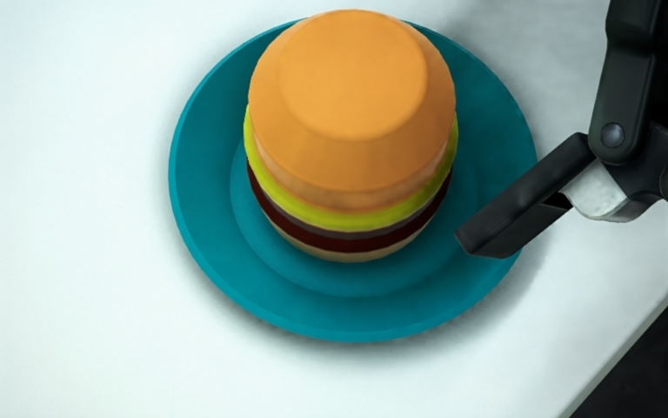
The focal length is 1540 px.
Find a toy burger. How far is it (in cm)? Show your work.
Location: (340, 133)
Endpoints: (244, 142), (458, 129)
Apparent size = √((458 − 244)² + (142 − 129)²) = 214 px
Physical size ≈ 5.3 cm
Distance = focal length × physical size / apparent size = 1540 × 5.3 / 214 = 38.1 cm
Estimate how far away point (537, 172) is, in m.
0.338
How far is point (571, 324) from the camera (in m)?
0.398
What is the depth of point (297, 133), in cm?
35.5
